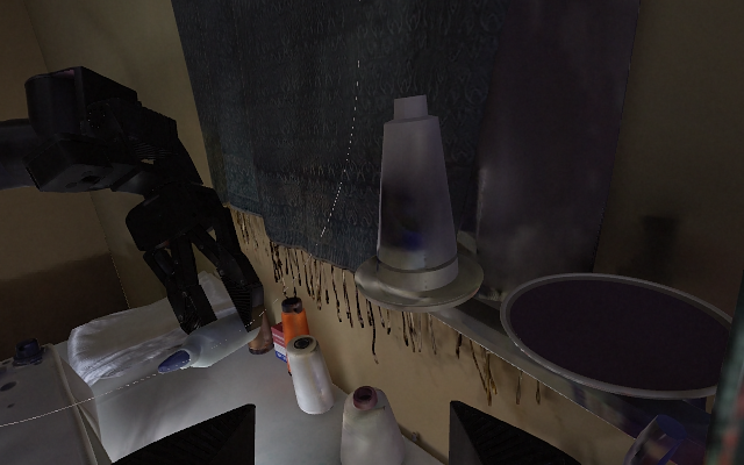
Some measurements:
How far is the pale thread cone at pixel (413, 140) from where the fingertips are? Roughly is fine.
18 cm

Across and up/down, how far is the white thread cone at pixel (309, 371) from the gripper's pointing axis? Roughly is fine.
left by 8 cm, down by 10 cm

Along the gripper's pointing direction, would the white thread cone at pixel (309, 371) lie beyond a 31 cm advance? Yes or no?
yes

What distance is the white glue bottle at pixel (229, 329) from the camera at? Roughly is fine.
38 cm

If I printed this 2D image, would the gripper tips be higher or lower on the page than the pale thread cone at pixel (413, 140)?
lower

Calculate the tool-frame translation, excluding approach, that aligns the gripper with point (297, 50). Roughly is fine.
left by 7 cm, up by 28 cm

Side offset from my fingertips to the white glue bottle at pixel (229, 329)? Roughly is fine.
left by 13 cm

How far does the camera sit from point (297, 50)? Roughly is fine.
42 cm

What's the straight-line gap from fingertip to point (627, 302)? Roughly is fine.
18 cm

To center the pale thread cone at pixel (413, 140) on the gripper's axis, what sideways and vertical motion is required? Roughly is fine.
right by 3 cm, up by 14 cm

